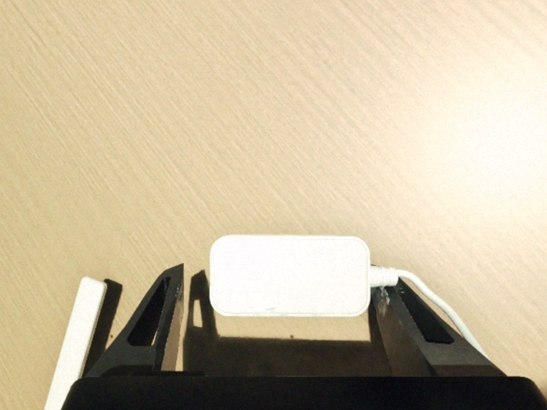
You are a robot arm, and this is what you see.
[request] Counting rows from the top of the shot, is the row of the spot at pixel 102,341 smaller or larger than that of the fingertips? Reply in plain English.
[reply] The row number is larger for the spot at pixel 102,341.
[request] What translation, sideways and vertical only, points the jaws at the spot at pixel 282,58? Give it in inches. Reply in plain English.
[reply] Needs 0.2 inches to the right and 2.9 inches up to point at the spot at pixel 282,58.
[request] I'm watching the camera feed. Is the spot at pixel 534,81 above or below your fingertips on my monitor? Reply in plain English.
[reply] In the photo, the spot at pixel 534,81 is above the fingertips.
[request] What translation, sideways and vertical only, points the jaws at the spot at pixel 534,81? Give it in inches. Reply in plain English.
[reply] Needs 3.9 inches to the right and 2.8 inches up to point at the spot at pixel 534,81.
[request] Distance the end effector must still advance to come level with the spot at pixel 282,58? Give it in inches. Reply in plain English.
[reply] 2.7 inches or so.
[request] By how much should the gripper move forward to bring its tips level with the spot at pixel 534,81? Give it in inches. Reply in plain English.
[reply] Around 1.1 inches to go.
